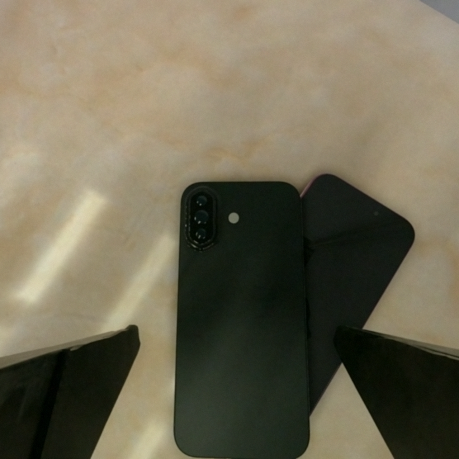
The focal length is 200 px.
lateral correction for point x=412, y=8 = right
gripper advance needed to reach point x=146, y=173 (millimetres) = 70
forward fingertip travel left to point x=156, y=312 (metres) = 0.03
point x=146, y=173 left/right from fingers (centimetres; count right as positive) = -6
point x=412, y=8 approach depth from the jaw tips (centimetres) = 14
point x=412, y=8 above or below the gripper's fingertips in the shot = above
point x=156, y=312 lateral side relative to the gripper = left
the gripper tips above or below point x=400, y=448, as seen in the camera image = above
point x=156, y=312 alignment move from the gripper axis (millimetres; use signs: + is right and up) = -49, -24
